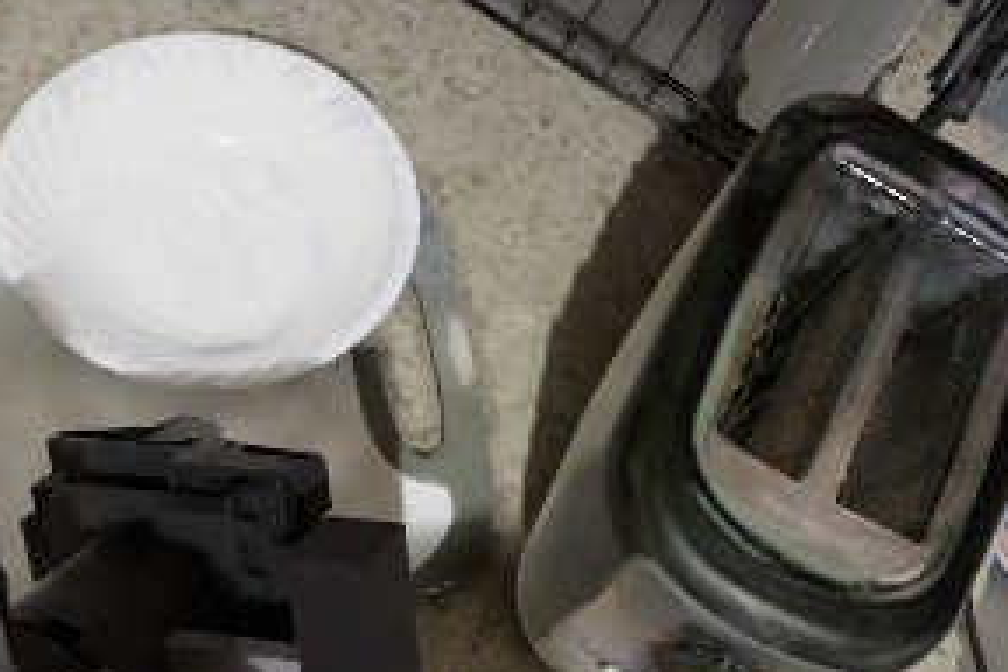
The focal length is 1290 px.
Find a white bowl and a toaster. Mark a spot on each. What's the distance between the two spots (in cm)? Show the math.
White bowl: at (127, 232), depth ~ 60.5 cm
Toaster: at (785, 362), depth ~ 62.1 cm
Difference in the image plane ~ 31.6 cm
Depth difference = 62.1 - 60.5 = 1.6 cm
Total distance = sqrt(difference in the image plane**2 + depth difference**2) = sqrt(31.6**2 + 1.6**2) = 31.6 cm
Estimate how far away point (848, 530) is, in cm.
46.1
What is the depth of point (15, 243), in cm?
54.6
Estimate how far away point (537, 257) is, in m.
0.685
